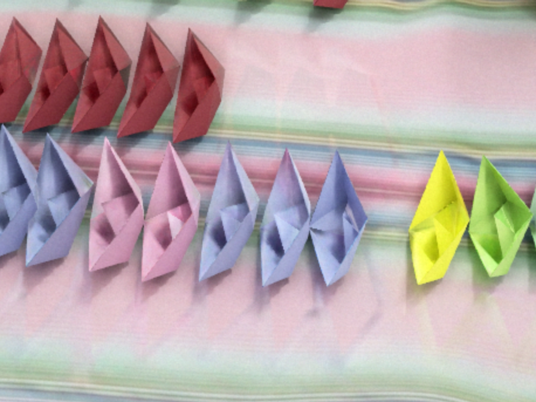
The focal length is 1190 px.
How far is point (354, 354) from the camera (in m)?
0.630
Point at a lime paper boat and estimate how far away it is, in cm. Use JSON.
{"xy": [489, 217], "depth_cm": 67.7}
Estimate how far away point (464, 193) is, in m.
0.688
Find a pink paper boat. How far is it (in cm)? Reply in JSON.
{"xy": [174, 230], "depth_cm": 64.7}
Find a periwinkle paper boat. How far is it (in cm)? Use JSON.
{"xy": [54, 242], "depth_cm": 63.7}
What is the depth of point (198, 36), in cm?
73.1
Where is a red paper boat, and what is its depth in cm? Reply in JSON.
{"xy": [18, 43], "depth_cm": 72.3}
